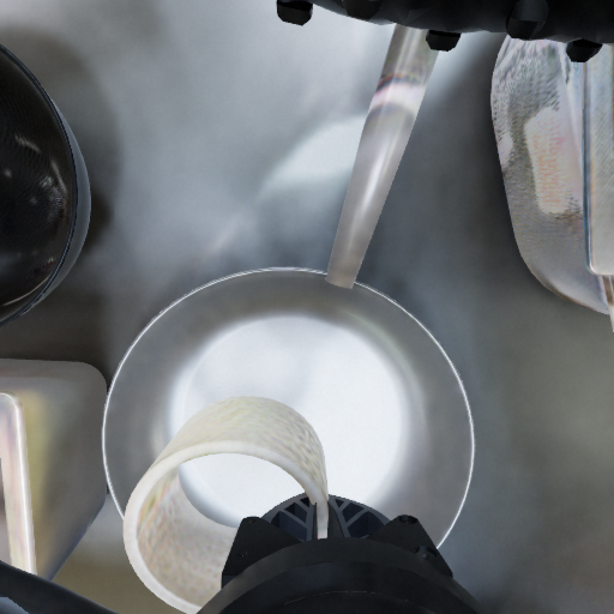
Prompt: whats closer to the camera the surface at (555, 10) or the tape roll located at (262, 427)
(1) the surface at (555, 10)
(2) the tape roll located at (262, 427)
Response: (1)

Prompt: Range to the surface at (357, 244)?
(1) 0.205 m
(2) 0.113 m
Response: (1)

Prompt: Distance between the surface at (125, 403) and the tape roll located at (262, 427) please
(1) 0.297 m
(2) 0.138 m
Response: (2)

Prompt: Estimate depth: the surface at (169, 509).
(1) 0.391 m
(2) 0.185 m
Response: (2)

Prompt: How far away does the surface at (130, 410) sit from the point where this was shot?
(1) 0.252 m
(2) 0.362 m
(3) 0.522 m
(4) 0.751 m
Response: (1)

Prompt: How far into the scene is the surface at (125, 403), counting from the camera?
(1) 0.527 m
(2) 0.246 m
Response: (2)

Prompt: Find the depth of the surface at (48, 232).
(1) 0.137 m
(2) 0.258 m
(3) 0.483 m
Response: (2)

